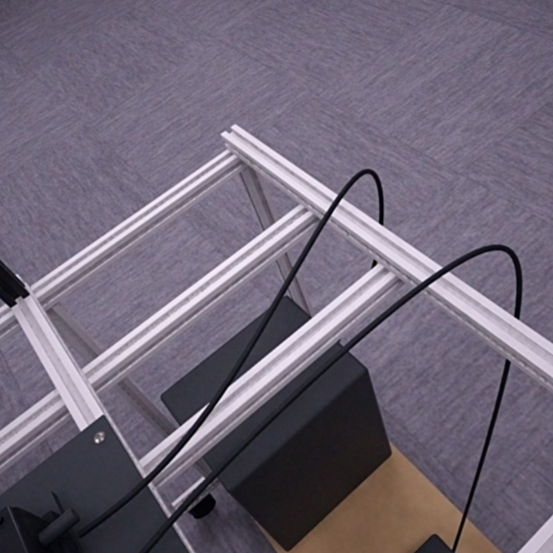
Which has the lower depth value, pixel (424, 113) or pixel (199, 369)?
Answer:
pixel (199, 369)
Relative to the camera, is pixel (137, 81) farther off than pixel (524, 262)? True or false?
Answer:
true
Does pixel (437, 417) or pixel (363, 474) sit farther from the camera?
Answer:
pixel (437, 417)
